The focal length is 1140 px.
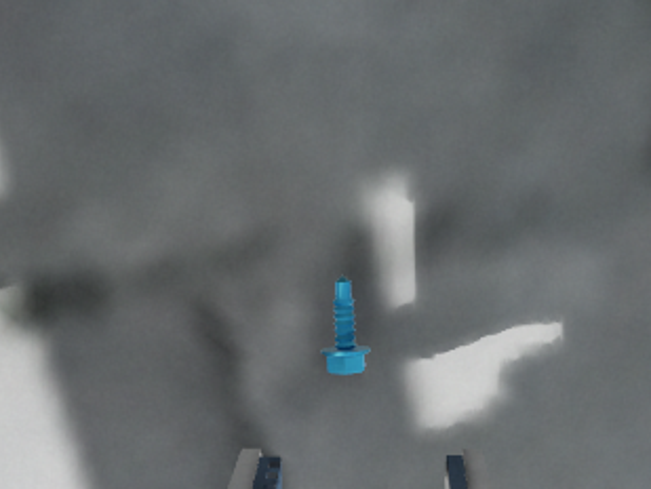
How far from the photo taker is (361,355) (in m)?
0.242

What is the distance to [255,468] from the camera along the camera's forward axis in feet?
0.666

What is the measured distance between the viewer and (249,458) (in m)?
0.207

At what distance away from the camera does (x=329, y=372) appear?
0.244 m

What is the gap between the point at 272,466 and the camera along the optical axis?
0.675 feet

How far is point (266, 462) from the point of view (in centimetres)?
20.5

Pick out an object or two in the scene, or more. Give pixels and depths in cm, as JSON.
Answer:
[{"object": "blue screw", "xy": [342, 357], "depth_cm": 24.1}]

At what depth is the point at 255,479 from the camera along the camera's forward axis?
0.655 feet
